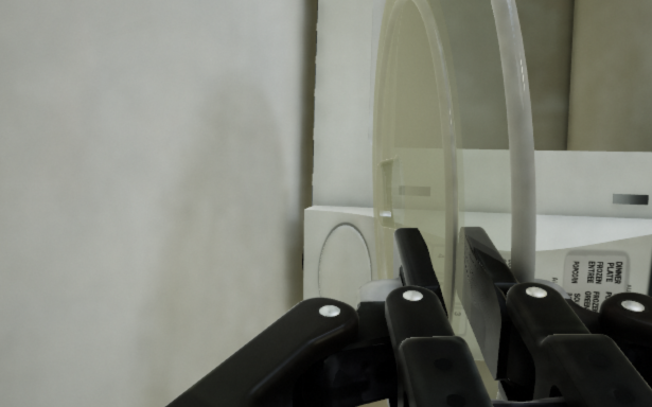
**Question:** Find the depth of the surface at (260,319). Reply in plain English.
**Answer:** Along the camera's viewing axis, the surface at (260,319) is 13.7 in out.

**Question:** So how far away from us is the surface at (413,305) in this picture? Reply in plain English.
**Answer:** Relative to the camera, the surface at (413,305) sits at a depth of 4.7 in.

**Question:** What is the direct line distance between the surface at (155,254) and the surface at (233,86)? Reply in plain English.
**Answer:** Going straight from the surface at (155,254) to the surface at (233,86) covers 4.3 in.

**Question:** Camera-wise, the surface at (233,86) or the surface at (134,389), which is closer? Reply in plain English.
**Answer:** Between the surface at (233,86) and the surface at (134,389), the one more in the foreground is the surface at (134,389).

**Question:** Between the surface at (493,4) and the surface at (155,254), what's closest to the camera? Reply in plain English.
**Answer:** Depth-wise, of the surface at (493,4) and the surface at (155,254), the nearer is the surface at (493,4).

